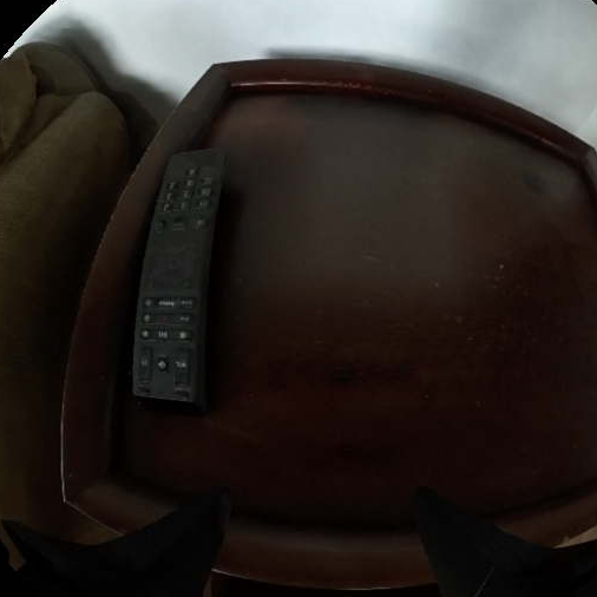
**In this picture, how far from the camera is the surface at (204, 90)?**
219 mm

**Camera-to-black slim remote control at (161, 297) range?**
152 mm

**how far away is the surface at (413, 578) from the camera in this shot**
86 mm

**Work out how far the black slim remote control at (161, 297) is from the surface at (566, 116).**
616 mm

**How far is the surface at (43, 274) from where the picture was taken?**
231 mm

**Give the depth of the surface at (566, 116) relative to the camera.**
240 mm

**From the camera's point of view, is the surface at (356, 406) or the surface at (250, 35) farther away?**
The surface at (250, 35)

